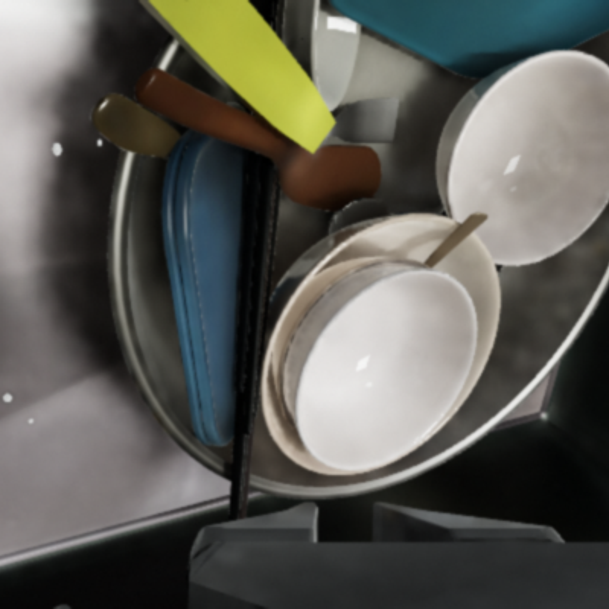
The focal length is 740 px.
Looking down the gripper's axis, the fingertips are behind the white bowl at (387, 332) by 22.8 cm.
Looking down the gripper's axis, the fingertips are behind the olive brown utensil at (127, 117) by 6.4 cm.
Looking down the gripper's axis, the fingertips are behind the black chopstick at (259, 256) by 15.3 cm.
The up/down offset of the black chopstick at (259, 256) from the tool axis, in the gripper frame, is 5.6 cm up.
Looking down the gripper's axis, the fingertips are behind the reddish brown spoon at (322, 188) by 20.0 cm.
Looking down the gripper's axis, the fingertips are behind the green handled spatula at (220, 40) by 8.3 cm.
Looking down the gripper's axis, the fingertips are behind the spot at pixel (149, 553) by 20.4 cm.
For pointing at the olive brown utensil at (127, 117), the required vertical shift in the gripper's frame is up.
